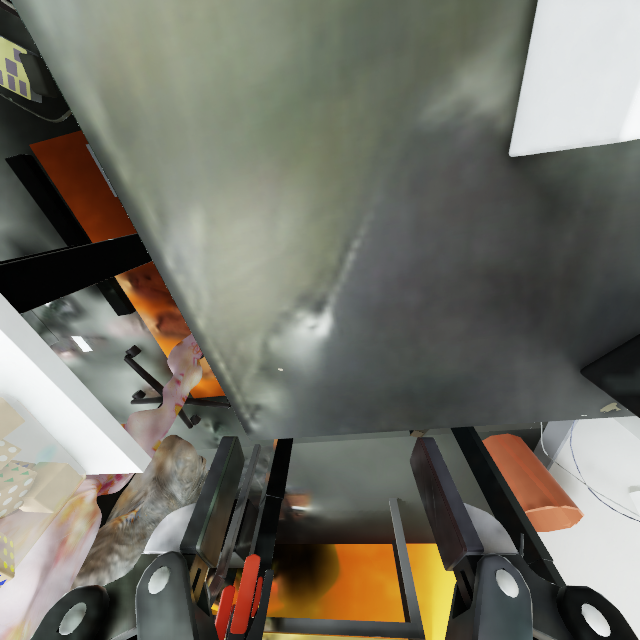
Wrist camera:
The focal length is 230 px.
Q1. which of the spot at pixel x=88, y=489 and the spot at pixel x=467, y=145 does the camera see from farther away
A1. spot at pixel x=88, y=489

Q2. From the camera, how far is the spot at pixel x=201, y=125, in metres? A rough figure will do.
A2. 0.11

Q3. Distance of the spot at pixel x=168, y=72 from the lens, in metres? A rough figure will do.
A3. 0.10

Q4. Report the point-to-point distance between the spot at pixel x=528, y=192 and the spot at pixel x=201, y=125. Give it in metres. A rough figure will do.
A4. 0.17

